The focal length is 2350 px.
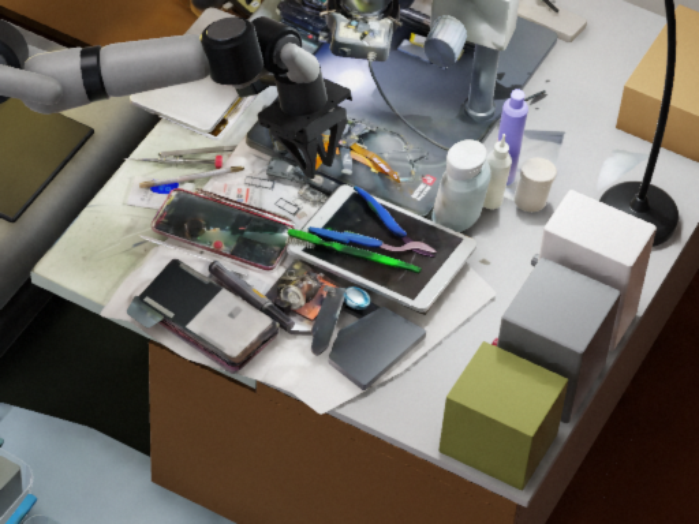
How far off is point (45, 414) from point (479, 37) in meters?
0.778

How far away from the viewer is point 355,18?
298.1cm

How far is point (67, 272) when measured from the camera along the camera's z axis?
114.46 inches

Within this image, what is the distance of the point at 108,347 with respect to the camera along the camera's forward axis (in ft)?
10.621

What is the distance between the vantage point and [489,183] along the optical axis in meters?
2.952

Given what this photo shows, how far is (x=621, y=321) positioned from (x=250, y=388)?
453 millimetres

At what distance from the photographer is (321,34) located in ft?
9.771

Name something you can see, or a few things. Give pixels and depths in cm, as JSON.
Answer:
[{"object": "green brush", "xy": [350, 251], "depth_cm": 289.3}, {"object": "dark grey cover", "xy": [381, 329], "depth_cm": 283.5}, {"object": "desk lamp", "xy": [642, 208], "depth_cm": 296.8}, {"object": "white tablet", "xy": [417, 291], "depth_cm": 285.6}]

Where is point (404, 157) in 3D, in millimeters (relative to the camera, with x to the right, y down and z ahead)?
(71, -134, 3018)

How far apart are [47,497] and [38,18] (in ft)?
2.516

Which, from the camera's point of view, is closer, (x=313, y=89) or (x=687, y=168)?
(x=313, y=89)

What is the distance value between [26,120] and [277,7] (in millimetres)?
382

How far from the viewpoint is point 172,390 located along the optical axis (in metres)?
2.918

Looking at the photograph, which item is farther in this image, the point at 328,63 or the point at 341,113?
the point at 328,63

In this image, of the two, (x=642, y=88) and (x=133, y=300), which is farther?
(x=642, y=88)

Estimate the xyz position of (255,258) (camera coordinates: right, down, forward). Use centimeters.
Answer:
(-11.5, -0.4, 290.6)

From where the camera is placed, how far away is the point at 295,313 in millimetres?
2846

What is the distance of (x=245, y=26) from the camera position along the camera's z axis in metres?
2.683
